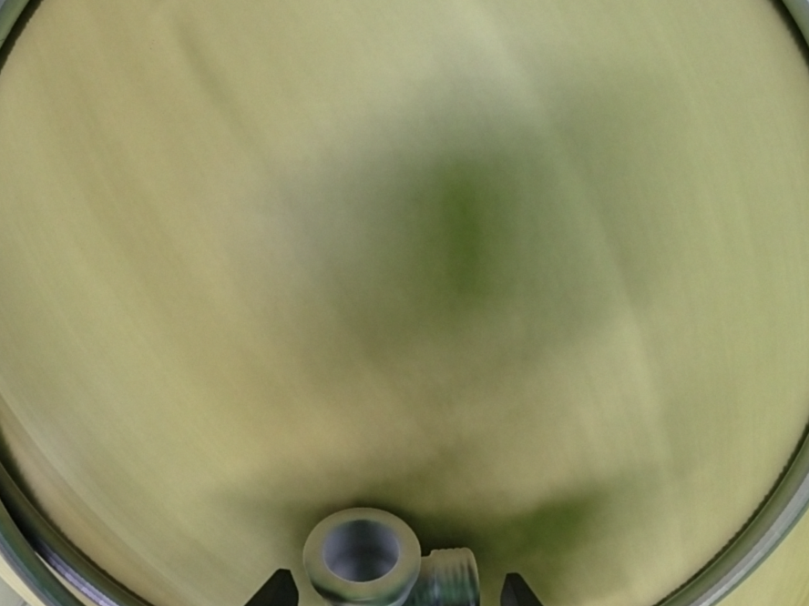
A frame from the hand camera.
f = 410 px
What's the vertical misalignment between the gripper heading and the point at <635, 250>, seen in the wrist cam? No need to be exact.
A correction of 3 inches up.
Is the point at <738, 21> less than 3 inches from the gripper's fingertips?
nope
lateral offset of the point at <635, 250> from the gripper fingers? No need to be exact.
Approximately 2 inches right.
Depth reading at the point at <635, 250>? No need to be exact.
About 3 inches from the camera.
